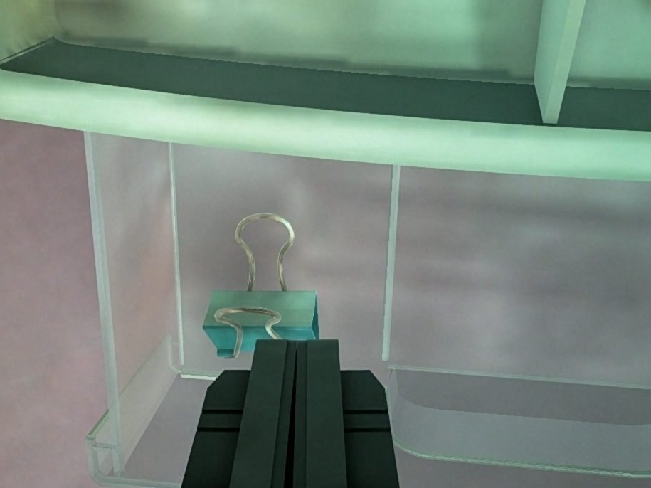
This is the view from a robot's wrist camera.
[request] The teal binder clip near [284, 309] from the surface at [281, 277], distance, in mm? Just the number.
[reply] 9
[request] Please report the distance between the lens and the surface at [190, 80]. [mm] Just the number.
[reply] 115
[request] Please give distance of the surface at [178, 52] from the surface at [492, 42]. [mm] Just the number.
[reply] 52
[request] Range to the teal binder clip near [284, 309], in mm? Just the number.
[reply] 201
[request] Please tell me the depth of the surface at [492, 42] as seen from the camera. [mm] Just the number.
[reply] 119
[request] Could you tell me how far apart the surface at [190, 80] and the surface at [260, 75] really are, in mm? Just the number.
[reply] 11
